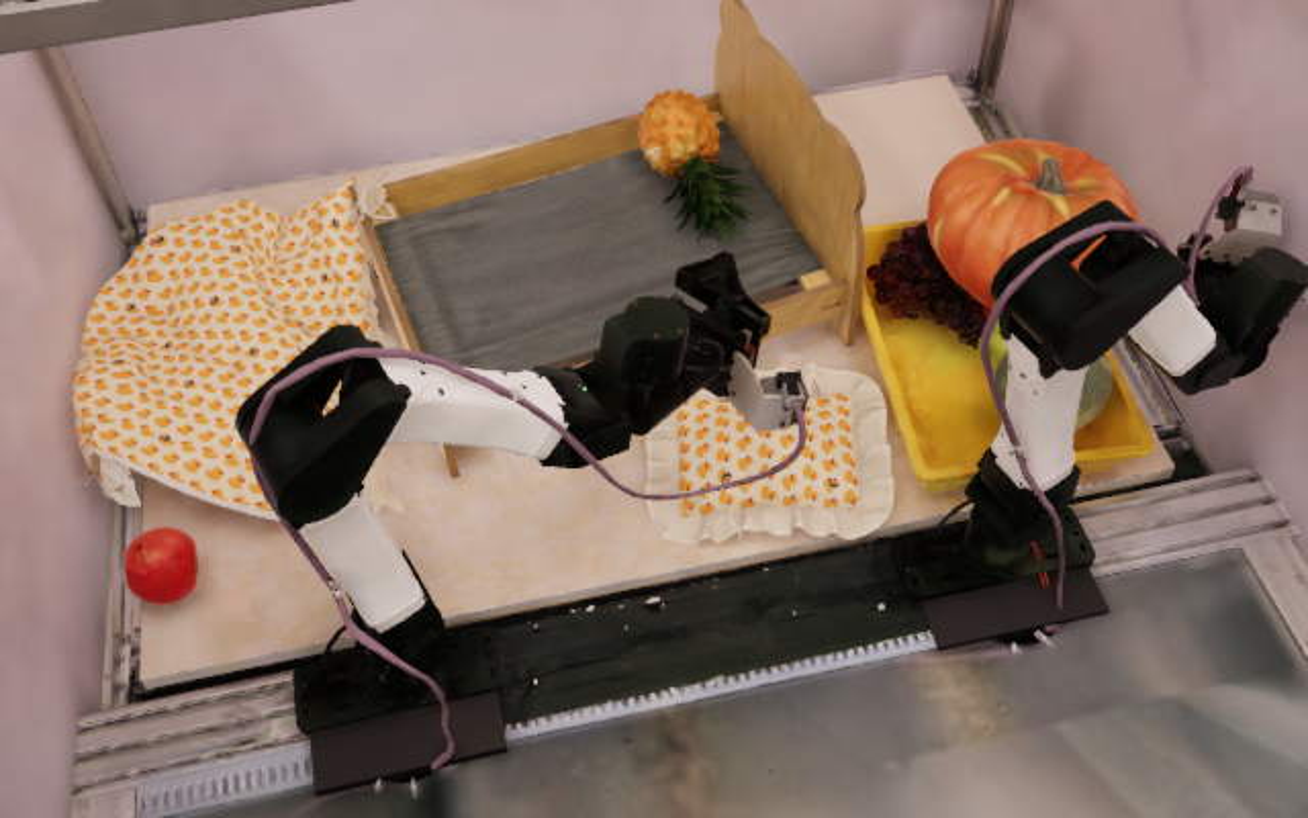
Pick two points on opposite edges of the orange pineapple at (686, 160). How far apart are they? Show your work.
Physical size ≈ 19.1 cm
Opposite edges: (653, 98), (727, 234)
Size in the image = √((727 - 653)² + (234 - 98)²) = 155 px
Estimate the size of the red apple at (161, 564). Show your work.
Physical size ≈ 7.7 cm
Opposite edges: (161, 527), (161, 604)
Size in the image = 604 - 527 = 77 px
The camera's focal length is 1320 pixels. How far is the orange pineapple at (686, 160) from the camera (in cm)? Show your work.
Distance from the camera = focal length · physical size / size in the image = 1320 · 19.1 / 155 = 162.7 cm
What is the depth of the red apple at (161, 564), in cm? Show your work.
Distance from the camera = focal length · physical size / size in the image = 1320 · 7.7 / 77 = 132.0 cm
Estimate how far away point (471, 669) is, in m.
1.286
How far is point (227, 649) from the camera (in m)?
1.327
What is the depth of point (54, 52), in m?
1.519
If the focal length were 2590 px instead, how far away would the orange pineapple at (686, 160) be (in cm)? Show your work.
Distance from the camera = focal length · physical size / size in the image = 2590 · 19.1 / 155 = 319.2 cm
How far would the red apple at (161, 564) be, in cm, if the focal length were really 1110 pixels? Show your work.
Distance from the camera = focal length · physical size / size in the image = 1110 · 7.7 / 77 = 111.0 cm
